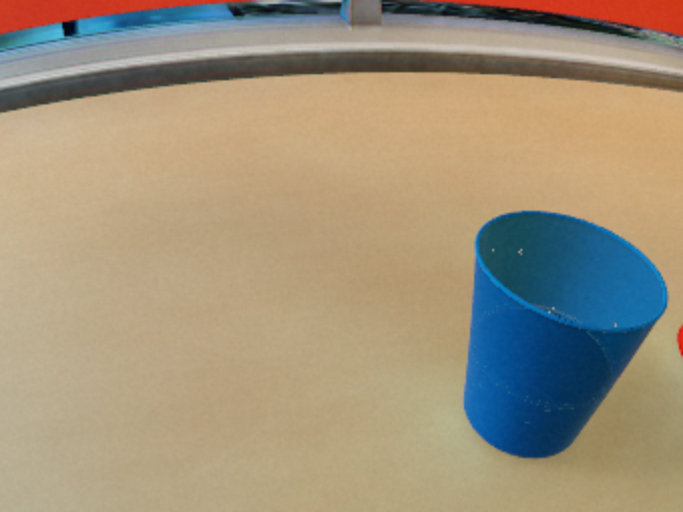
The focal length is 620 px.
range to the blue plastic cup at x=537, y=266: 26.5 cm
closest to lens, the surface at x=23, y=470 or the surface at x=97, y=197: The surface at x=23, y=470
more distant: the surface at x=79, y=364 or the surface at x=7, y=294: The surface at x=7, y=294
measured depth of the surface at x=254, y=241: 37.4 cm
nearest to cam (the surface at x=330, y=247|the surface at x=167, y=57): The surface at x=330, y=247
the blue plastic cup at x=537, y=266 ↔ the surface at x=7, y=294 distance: 28.3 cm
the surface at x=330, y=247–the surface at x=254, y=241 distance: 4.6 cm
